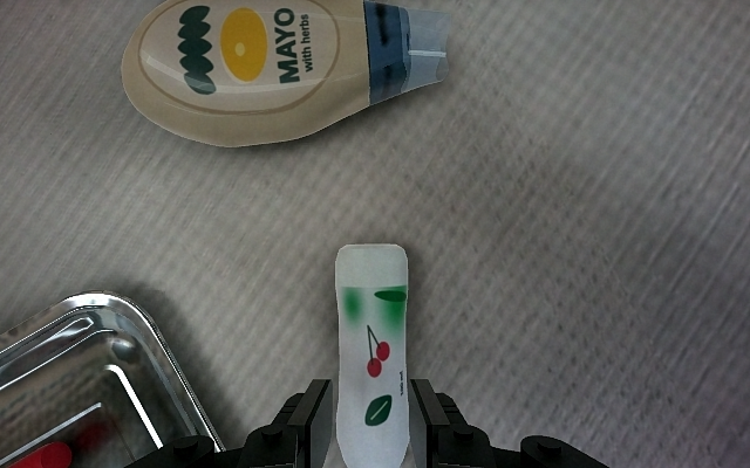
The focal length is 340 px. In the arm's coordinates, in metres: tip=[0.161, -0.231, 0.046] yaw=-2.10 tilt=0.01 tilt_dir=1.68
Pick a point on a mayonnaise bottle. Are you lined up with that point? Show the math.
Mayonnaise bottle: pixel (216, 55)
Going straight down, the gripper lands at: (371, 380)
Offset right in the image ≈ -0.067 m
Offset up in the image ≈ 0.142 m
Image right, in the arm's axes = (cos(yaw), sin(yaw)) = (cos(-2.10), sin(-2.10)) = (-0.505, -0.863)
Image up, in the arm's axes = (-sin(yaw), cos(yaw)) = (0.863, -0.505)
Move = offset right · image right + offset up · image up = -0.067 · (-0.505, -0.863) + 0.142 · (0.863, -0.505) = (0.156, -0.014) m
Target = tip + move = (0.161, -0.231) + (0.156, -0.014) = (0.317, -0.245) m
Length of the move = √(0.156² + (-0.014)²) = 0.157 m
Lined up (within 0.02 m)? 0.157 ≥ 0.02, so no
